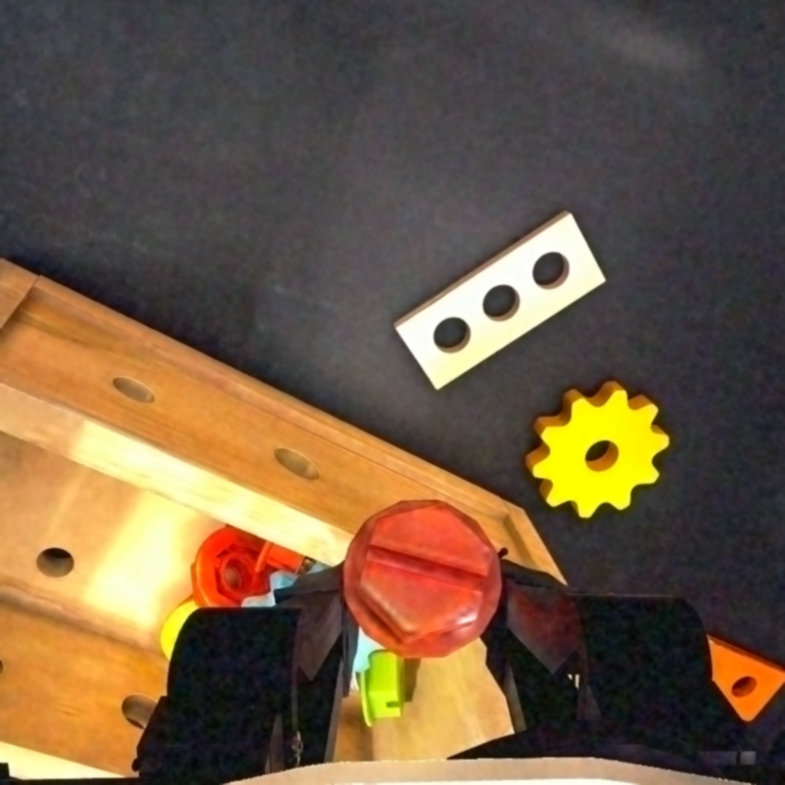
Operator: Is the short strip at column 461, row 360 left or right of the gripper, and by how much in centimeters? No need to be exact.
Robot: right by 2
Operator: Relative to my gripper, is the yellow gear at column 578, row 433 on the left or the right?
Robot: right
Operator: Tell me whether the short strip at column 461, row 360 is above or below the gripper axis in the wrist view, and how far. In centimeters, please. No need to be exact.
Robot: up by 4
